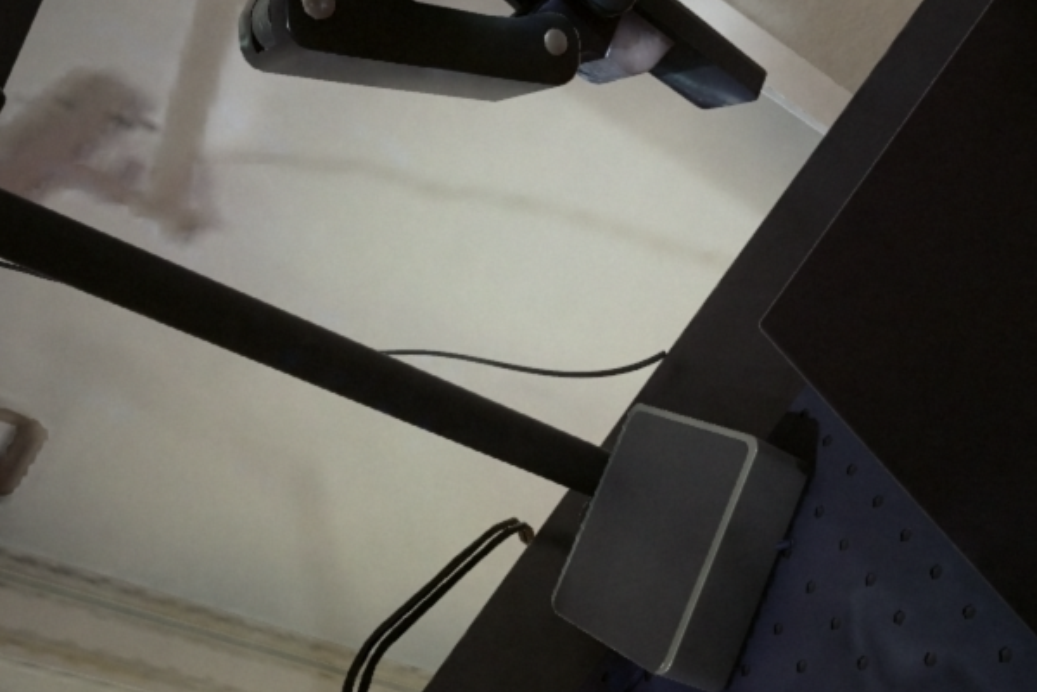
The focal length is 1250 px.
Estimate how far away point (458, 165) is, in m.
1.377
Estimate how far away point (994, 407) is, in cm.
43.1
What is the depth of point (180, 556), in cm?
149.9
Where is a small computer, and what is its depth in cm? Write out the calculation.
Pixel: (693, 608)
Opposite edges: (630, 660), (724, 427)
Span in the image = √((724 - 630)² + (660 - 427)²) = 251 px
Real span ≈ 11.8 cm
Distance from the camera = focal length · real span / span in the image = 1250 · 11.8 / 251 = 58.8 cm
